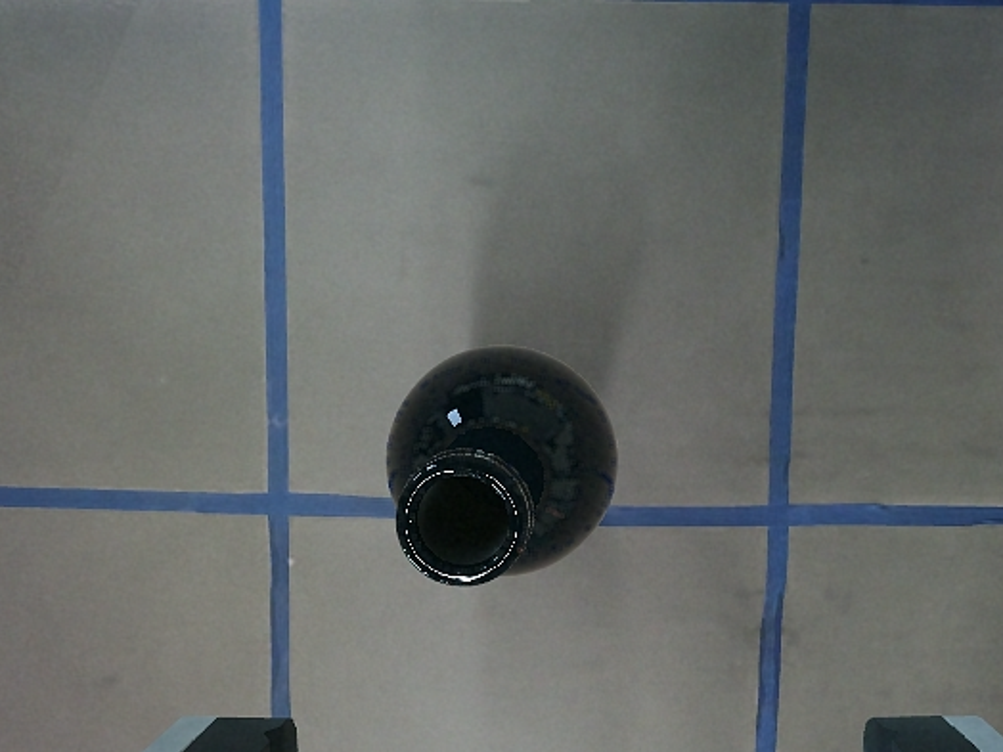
Prompt: the black wine bottle at (504, 469), width
[inches] No need to be exact. Write numbers in words.
Response: Three inches

Prompt: If I'm looking through this camera, how far away is the black wine bottle at (504, 469), in inches? No need to be exact. Write numbers in words.
Response: Seven inches

